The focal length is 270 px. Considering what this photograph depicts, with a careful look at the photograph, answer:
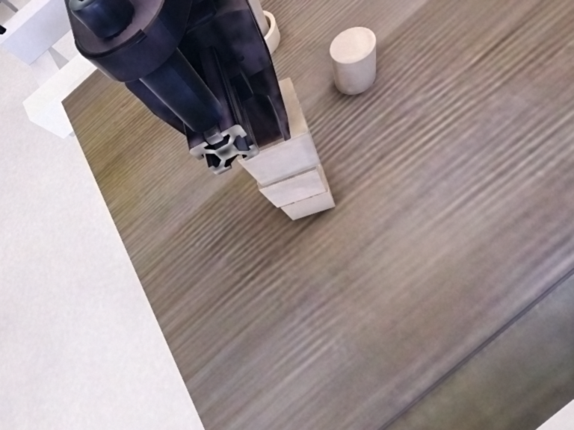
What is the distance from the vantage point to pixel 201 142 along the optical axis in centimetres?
4.6

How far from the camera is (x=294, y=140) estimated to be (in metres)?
0.106

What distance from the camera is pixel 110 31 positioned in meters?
0.028

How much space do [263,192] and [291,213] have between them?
0.039 metres

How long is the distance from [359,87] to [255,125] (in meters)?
0.133

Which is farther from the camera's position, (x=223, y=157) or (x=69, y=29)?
(x=69, y=29)

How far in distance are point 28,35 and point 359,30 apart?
1.711 ft

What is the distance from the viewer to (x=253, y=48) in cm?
5.5

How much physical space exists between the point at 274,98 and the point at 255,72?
0.012 m

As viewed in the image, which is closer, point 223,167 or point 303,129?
point 223,167

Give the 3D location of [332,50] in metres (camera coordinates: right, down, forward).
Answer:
(0.030, -0.108, 0.179)

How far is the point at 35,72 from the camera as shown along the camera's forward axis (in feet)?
1.408

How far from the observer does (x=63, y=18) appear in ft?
1.393

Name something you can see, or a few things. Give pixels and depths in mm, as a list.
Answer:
- short pale cylinder (346, 56): 175 mm

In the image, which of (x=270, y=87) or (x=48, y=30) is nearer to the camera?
(x=270, y=87)

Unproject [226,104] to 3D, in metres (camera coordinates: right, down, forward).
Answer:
(-0.010, -0.019, 0.046)

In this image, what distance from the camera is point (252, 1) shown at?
0.663ft

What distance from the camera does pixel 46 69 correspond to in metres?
0.423
